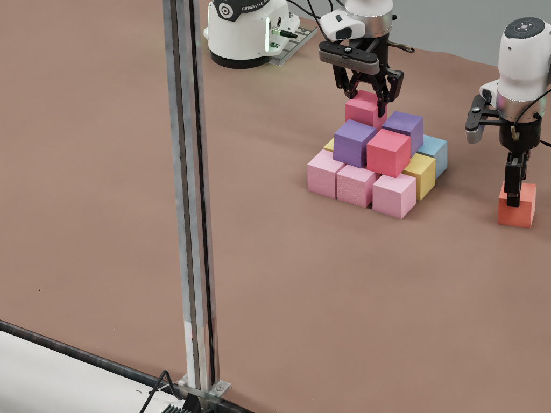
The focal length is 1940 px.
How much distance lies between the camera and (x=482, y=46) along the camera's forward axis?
18.514 feet

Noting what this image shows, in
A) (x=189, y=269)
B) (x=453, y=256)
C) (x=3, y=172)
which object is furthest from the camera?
(x=3, y=172)

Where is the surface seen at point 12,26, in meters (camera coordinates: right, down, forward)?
(-0.582, -0.400, 4.283)

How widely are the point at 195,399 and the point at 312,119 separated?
0.964 meters

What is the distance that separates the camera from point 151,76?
408.5cm

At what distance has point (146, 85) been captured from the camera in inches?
159.61

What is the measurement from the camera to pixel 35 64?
4.139 m

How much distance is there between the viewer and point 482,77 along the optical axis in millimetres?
4042

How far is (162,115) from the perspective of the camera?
12.975 feet

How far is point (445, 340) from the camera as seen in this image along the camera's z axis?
3322 mm

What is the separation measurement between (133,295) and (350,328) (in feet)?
1.310

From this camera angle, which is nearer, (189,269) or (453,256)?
(189,269)

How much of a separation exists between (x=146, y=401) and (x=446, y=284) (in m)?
0.637

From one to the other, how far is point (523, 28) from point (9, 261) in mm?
1021

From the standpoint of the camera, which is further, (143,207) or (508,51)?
(143,207)

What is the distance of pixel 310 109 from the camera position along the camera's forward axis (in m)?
3.957

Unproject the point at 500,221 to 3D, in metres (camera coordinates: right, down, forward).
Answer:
(0.418, 0.028, 3.598)
